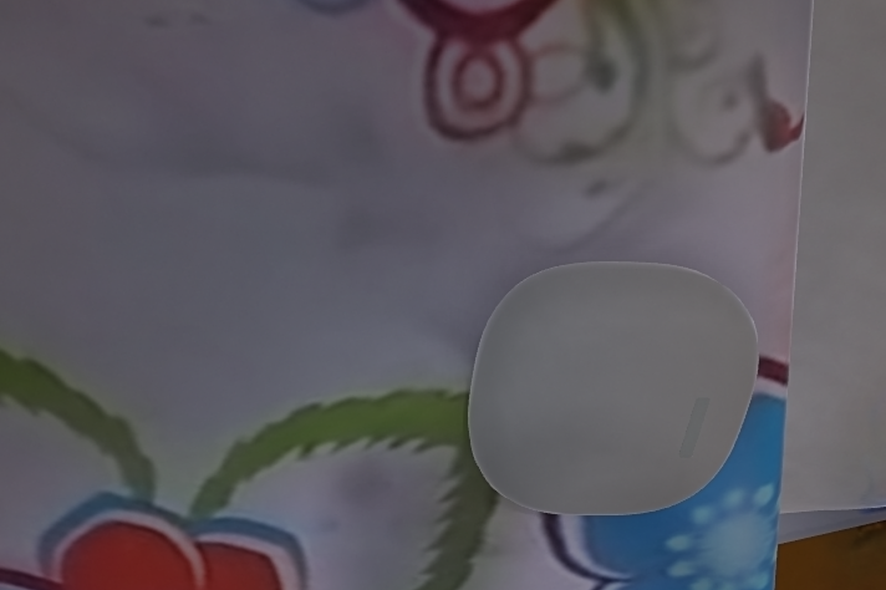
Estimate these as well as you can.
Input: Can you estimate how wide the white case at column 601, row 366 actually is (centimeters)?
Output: The width across the white case at column 601, row 366 works out to 4.6 cm.
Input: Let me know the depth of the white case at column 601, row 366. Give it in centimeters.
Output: The white case at column 601, row 366 is at a depth of 14.3 cm.
